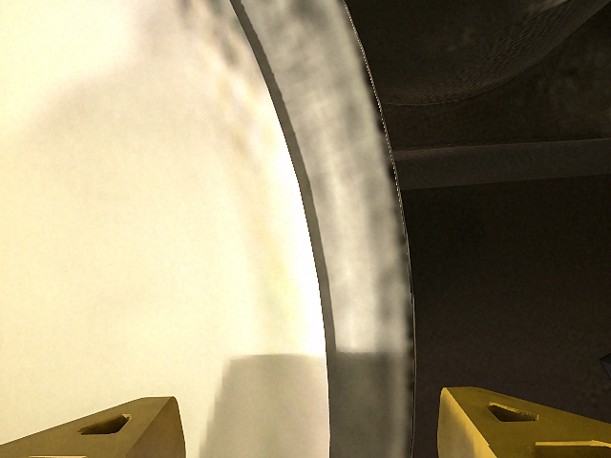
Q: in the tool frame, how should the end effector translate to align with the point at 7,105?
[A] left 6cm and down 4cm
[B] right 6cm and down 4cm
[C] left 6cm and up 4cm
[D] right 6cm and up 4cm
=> [C]
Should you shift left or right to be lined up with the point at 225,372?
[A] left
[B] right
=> [A]
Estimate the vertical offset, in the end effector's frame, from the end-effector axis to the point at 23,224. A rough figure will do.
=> Up 2cm.
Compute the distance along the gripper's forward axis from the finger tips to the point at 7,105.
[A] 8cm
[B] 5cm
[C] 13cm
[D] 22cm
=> [B]
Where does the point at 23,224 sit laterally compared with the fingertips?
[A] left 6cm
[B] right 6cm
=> [A]
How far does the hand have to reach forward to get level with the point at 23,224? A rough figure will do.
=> 3cm.
